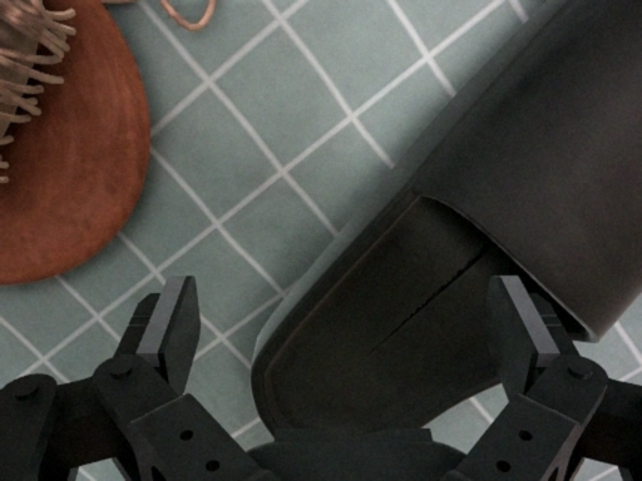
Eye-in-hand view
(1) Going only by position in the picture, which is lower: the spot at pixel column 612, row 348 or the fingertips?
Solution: the spot at pixel column 612, row 348
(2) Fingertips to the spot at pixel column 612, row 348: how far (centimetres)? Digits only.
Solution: 18.0
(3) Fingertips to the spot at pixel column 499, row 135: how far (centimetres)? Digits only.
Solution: 7.8
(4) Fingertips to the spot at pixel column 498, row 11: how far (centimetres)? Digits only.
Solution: 13.4
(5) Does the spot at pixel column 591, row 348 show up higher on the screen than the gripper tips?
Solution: no
